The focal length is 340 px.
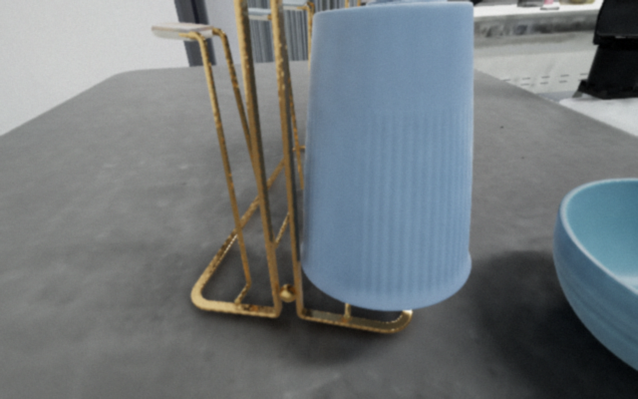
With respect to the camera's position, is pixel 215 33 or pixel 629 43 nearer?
pixel 215 33

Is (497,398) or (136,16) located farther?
(136,16)

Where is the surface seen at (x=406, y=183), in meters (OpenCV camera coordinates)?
(0.030, -0.006, 0.116)

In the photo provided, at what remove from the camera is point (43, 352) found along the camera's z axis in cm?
17.8

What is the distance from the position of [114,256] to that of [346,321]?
17.4 centimetres

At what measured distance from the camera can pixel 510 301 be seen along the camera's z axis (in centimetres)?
19.3

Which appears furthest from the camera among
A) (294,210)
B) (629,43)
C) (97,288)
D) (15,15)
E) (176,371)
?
(15,15)

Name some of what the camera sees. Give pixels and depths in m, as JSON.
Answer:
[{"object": "gold wire cup rack", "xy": [287, 292], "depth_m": 0.172}, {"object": "blue cup", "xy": [367, 179], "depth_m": 0.118}]

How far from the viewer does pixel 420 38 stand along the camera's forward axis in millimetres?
101

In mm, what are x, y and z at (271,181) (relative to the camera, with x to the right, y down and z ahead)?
(-45, -18, 319)

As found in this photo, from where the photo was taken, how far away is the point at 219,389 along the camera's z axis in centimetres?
15.8

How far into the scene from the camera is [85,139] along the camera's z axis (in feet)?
1.442

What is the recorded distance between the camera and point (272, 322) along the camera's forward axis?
0.617 feet

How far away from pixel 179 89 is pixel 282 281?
55.7 centimetres

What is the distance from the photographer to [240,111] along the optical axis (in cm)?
17.3

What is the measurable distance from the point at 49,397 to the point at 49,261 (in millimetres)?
115

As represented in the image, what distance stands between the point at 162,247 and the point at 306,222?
148 millimetres

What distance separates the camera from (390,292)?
0.436ft
